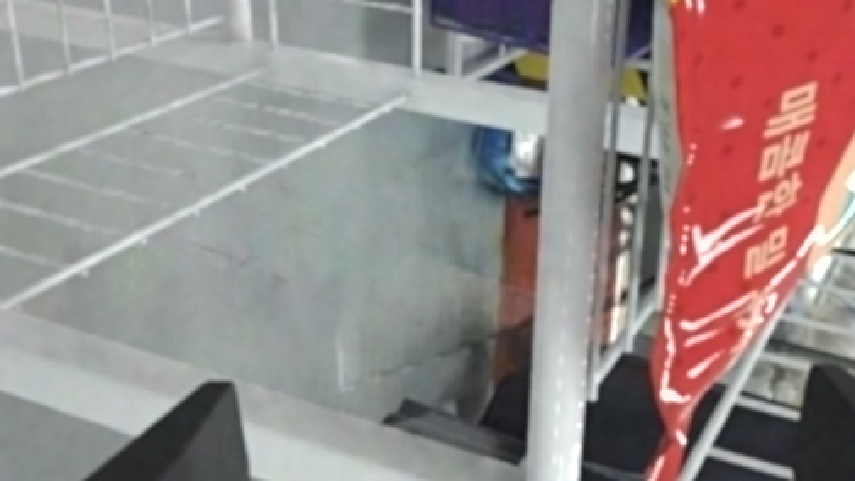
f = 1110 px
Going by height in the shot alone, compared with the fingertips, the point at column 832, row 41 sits higher.
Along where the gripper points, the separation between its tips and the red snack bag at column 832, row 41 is 68 mm.
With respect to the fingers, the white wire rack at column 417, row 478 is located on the left.
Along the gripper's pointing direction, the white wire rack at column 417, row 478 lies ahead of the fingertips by 80 mm.
